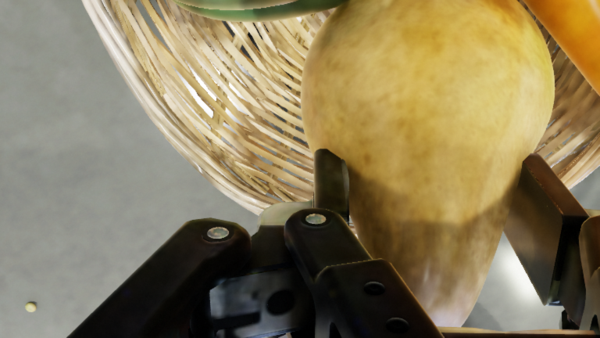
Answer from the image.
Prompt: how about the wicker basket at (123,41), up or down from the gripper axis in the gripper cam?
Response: Up

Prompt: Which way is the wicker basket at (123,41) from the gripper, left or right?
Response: Left

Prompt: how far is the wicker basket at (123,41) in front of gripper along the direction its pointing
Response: 0.019 m

